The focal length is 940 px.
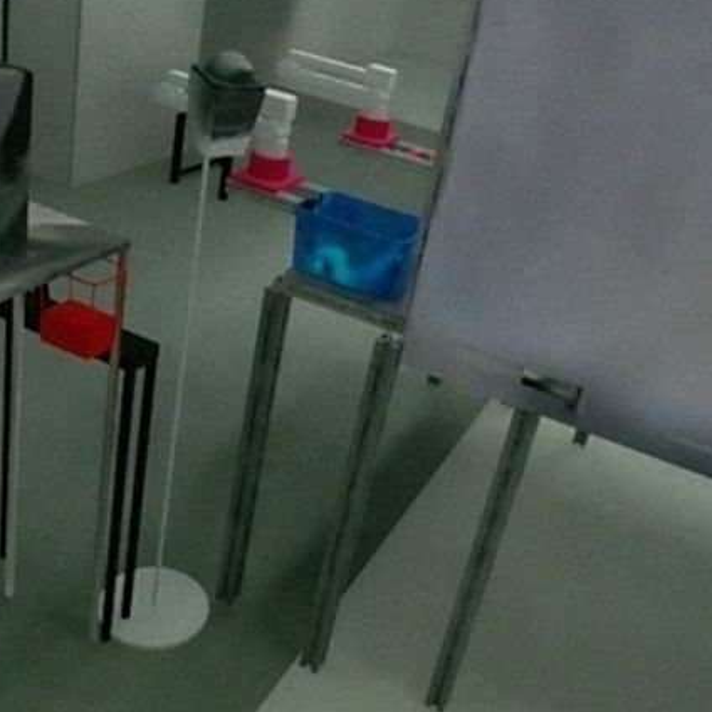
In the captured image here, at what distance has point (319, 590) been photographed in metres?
1.774

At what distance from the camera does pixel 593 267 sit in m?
1.385

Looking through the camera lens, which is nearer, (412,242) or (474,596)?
(412,242)

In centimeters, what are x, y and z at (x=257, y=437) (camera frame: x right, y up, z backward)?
(-18.4, -15.3, -178.0)

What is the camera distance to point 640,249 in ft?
4.421

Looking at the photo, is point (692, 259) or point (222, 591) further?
point (222, 591)

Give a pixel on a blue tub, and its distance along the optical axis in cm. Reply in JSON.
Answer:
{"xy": [365, 247], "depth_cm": 158.2}

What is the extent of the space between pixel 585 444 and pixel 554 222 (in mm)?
1528

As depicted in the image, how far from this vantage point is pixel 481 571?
1672 mm

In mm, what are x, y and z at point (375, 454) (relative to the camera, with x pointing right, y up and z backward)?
(34, -168, -1632)

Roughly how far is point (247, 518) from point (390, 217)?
2.164 ft

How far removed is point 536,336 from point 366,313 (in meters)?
0.297

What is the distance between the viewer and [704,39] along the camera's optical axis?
3.997 feet

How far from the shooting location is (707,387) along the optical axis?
1378 millimetres

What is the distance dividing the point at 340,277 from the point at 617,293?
479 millimetres

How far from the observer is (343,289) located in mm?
1618

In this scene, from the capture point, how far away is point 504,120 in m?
1.362
